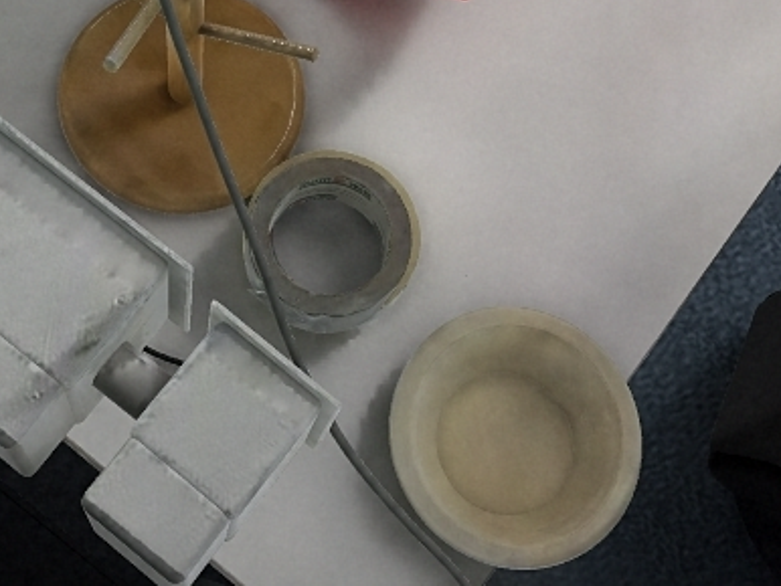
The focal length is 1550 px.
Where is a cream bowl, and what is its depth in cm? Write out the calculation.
Location: (518, 427)
Edge pixels: (514, 307), (514, 569)
Size in the image = 569 - 307 = 262 px
Physical size ≈ 16.0 cm
Depth = focal length · physical size / size in the image = 1550 · 16.0 / 262 = 94.7 cm
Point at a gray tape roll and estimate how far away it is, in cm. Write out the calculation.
Location: (308, 180)
Edge pixels: (309, 159), (366, 321)
Size in the image = √((366 - 309)² + (321 - 159)²) = 172 px
Physical size ≈ 10.7 cm
Depth = focal length · physical size / size in the image = 1550 · 10.7 / 172 = 96.4 cm
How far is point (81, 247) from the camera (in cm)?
64.1
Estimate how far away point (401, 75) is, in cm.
107.8
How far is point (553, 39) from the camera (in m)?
1.099
